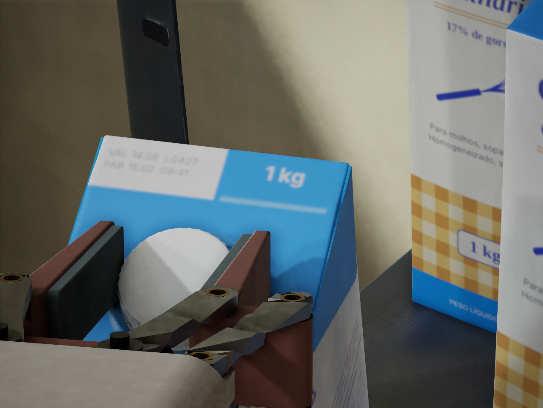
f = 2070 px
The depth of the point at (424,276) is 0.851 m.
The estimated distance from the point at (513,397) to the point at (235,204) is 0.199 m.
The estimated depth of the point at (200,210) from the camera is 0.586 m.
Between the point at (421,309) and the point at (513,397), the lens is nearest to the point at (513,397).
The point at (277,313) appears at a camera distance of 0.484 m.
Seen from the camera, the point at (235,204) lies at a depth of 0.586 m.
